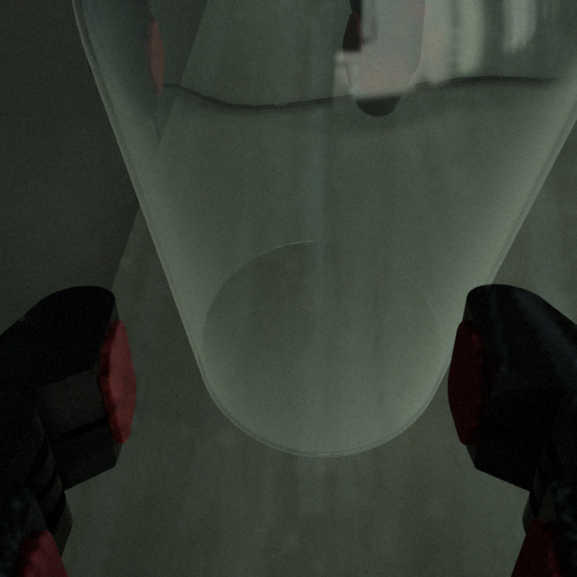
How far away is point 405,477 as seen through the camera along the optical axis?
274mm

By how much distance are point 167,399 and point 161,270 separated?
9.4 centimetres

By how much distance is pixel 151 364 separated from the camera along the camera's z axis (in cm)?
31.4

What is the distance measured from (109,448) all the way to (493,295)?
0.422 ft

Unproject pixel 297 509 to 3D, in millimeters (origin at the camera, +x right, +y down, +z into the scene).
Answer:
(5, 112, 266)

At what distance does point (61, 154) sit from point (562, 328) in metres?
1.610

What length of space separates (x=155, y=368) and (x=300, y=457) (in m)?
0.101

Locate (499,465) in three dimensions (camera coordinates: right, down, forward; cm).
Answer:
(6.1, 5.1, 15.2)

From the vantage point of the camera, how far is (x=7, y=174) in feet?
4.860

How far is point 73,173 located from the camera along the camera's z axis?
58.20 inches

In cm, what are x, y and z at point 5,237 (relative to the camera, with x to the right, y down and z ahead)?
(-72.8, -13.2, 135.0)

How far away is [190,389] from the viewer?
30.5cm

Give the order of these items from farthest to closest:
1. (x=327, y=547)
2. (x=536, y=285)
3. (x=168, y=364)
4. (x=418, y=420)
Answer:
(x=536, y=285), (x=168, y=364), (x=418, y=420), (x=327, y=547)

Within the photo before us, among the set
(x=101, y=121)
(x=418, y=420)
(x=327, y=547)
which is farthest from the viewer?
(x=101, y=121)

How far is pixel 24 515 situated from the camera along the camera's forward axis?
0.332ft

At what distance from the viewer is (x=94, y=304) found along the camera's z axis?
168 mm

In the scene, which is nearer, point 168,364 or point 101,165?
point 168,364

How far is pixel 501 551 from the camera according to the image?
25.4 cm

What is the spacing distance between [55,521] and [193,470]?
14.8 cm

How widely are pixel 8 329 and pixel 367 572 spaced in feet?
0.645

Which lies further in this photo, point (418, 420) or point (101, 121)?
point (101, 121)

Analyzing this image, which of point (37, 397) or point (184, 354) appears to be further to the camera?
point (184, 354)

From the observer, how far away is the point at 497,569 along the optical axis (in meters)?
0.250
